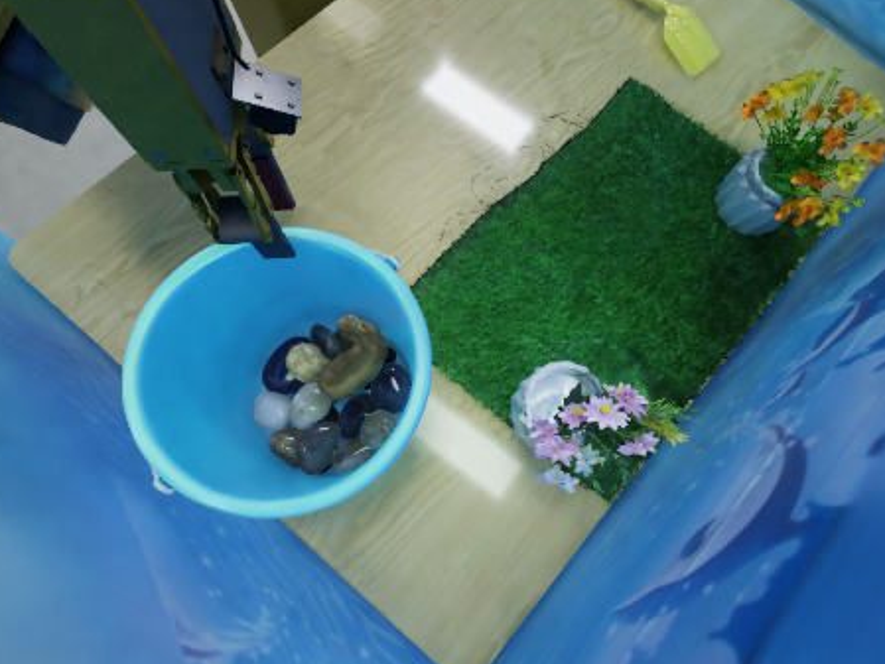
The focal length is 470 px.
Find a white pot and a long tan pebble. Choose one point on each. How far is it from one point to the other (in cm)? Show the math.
White pot: at (550, 428), depth ≈ 39.7 cm
Long tan pebble: at (369, 359), depth ≈ 46.7 cm
Offset across the image ≈ 18.1 cm
Depth offset = 46.7 − 39.7 = 7.0 cm
Distance = √(offset across the image² + depth offset²) = √(18.1² + 7.0²) = 19.4 cm
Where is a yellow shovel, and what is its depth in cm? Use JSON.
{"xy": [700, 52], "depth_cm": 63.9}
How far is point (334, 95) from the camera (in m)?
0.596
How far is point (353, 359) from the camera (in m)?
0.465
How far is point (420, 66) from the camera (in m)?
0.617
